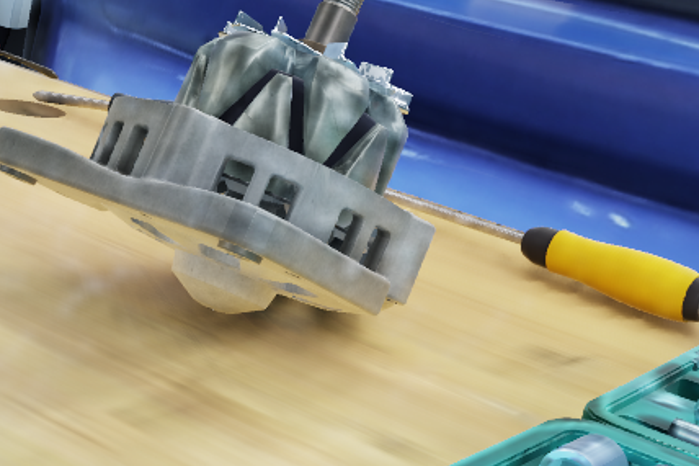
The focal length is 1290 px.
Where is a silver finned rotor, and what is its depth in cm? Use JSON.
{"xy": [335, 49], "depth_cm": 49.2}
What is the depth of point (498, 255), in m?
0.70
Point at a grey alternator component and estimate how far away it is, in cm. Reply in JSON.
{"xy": [281, 156], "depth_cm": 45.2}
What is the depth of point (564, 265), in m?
0.66
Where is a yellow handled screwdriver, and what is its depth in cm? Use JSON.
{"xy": [636, 273], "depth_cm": 63.0}
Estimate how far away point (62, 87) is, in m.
0.95
